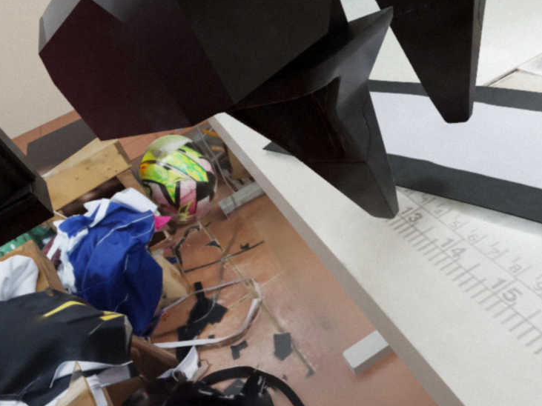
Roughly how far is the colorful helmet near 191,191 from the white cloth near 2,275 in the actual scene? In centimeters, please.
The actual distance between the colorful helmet near 191,191 and the white cloth near 2,275 is close to 76.2 centimetres.

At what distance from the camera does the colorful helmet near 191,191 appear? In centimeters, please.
The camera is separated from the colorful helmet near 191,191 by 133.5 centimetres.

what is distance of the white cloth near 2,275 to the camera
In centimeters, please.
Looking through the camera, the white cloth near 2,275 is about 60.2 centimetres away.

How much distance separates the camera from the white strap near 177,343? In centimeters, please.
The picture puts the white strap near 177,343 at a depth of 102.7 centimetres.

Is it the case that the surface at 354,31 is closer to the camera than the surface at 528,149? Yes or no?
Yes.

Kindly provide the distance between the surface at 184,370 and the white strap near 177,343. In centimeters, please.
The estimated distance from the white strap near 177,343 to the surface at 184,370 is 9.9 centimetres.

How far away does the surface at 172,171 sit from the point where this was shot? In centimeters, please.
Relative to the camera, the surface at 172,171 sits at a depth of 132.9 centimetres.

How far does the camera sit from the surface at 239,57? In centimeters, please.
From where the picture was taken, the surface at 239,57 is about 6.1 centimetres away.

